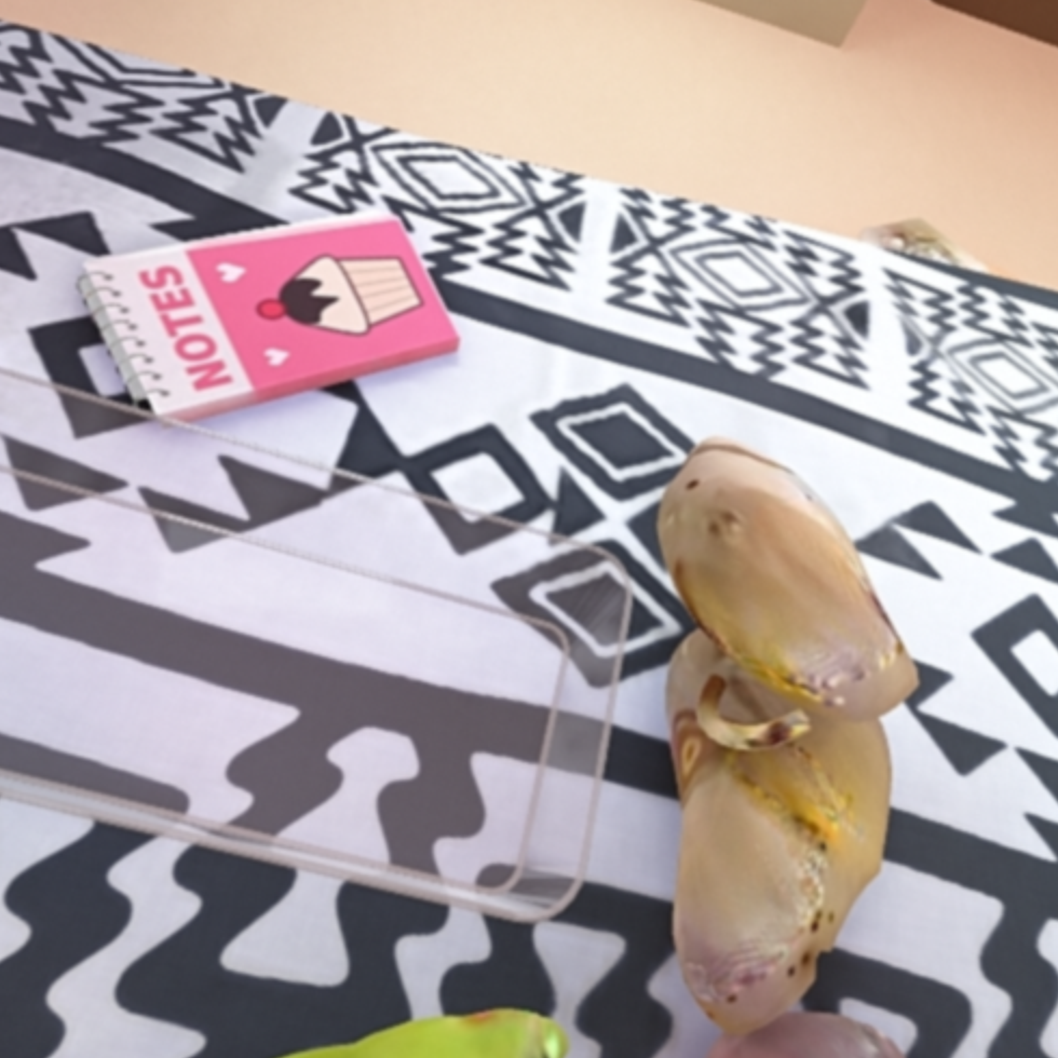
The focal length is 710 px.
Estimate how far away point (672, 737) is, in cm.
23.1
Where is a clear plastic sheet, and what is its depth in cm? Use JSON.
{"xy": [327, 689], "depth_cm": 23.4}
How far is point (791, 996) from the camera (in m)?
0.188
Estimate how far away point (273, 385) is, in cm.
27.4
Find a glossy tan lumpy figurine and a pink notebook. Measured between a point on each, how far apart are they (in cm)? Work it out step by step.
Glossy tan lumpy figurine: pixel (782, 836), depth ≈ 18.9 cm
Pink notebook: pixel (238, 331), depth ≈ 28.1 cm
Gap in the image plane ≈ 24.2 cm
Depth gap = 28.1 - 18.9 = 9.2 cm
Distance = √(gap in the image plane² + depth gap²) = √(24.2² + 9.2²) = 25.9 cm
